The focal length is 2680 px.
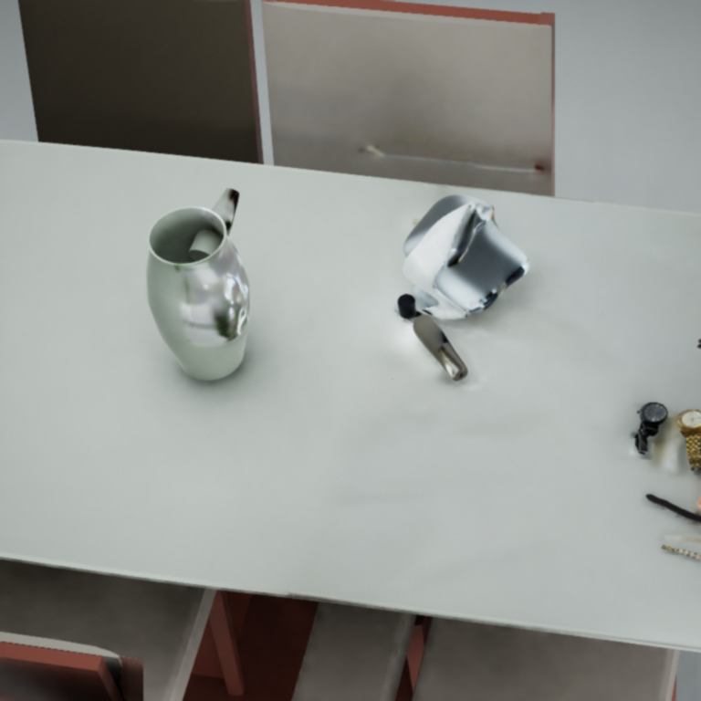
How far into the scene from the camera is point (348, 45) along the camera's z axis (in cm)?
472.6

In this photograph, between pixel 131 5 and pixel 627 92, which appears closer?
pixel 131 5

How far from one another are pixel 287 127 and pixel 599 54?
1322 mm

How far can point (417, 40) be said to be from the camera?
15.370ft

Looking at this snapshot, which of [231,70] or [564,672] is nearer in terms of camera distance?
[564,672]

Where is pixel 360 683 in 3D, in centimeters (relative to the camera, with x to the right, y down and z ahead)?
(1.7, 54.7, 440.2)

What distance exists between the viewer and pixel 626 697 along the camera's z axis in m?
4.336

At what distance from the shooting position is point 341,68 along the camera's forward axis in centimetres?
476.0

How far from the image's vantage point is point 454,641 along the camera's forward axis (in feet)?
14.562

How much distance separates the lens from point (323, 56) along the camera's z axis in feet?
15.594

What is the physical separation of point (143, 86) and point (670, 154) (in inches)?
54.33

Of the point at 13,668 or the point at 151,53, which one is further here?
the point at 151,53

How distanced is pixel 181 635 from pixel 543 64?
116.9cm

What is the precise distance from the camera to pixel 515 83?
15.399 ft

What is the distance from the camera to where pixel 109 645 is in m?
4.497

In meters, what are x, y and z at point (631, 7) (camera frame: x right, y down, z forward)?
(0.636, -0.777, 6.073)

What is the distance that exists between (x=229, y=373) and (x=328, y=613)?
0.437 metres
